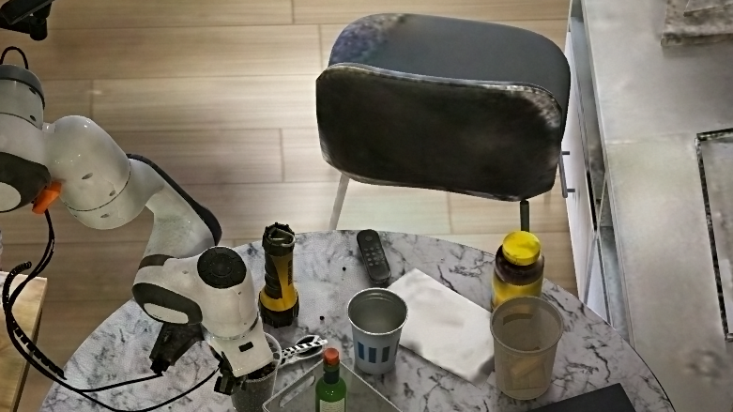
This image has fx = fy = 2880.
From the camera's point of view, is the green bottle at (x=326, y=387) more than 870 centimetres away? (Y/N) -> N
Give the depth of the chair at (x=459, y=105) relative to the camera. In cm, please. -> 501
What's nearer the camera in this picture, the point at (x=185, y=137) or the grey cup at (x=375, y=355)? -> grey cup at (x=375, y=355)
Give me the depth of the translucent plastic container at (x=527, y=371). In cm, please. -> 452
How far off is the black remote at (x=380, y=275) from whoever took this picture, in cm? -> 474
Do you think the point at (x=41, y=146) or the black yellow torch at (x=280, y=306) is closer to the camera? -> point at (x=41, y=146)
